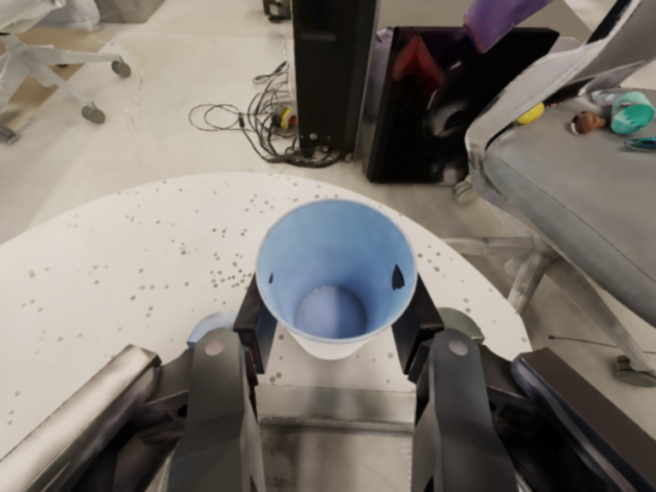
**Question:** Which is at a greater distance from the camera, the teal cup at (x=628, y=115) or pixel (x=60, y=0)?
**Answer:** pixel (x=60, y=0)

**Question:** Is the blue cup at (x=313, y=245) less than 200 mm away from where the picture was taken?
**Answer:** Yep

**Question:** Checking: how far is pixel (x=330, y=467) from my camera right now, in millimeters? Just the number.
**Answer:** 184

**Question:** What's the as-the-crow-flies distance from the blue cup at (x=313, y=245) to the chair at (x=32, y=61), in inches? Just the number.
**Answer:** 66.6

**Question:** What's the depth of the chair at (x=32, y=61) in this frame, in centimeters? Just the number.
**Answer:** 107.3

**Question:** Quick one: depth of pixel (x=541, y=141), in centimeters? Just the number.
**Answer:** 45.5

